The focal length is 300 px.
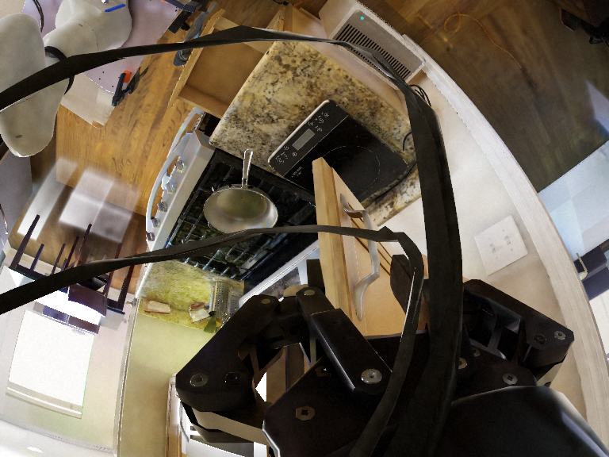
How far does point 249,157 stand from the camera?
786 millimetres

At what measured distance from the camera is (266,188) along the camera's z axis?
42.77 inches

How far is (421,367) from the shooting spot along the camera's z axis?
79 millimetres

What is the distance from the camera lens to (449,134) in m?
0.93

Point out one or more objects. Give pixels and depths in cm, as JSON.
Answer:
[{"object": "silver frying pan", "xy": [227, 204], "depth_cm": 106.0}, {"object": "oven door handle", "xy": [174, 151], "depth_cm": 97.6}, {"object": "stove grate", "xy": [289, 187], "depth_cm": 102.2}]

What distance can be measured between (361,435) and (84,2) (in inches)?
30.18

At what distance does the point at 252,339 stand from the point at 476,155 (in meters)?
0.94

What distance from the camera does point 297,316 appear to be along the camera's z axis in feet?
0.39

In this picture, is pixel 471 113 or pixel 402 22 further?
pixel 402 22

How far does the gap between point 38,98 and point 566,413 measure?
0.58 meters

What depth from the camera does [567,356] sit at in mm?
423

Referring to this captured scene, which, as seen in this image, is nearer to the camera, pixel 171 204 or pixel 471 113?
pixel 471 113

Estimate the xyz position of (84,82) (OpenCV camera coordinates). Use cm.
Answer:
(-62.4, -41.5, 61.1)

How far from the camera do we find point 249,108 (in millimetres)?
786

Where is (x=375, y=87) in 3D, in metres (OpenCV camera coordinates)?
(0.276, -0.548, 1.049)

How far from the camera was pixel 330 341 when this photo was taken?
85mm

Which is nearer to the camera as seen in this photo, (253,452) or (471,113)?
(253,452)

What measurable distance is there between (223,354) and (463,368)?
7.2 cm
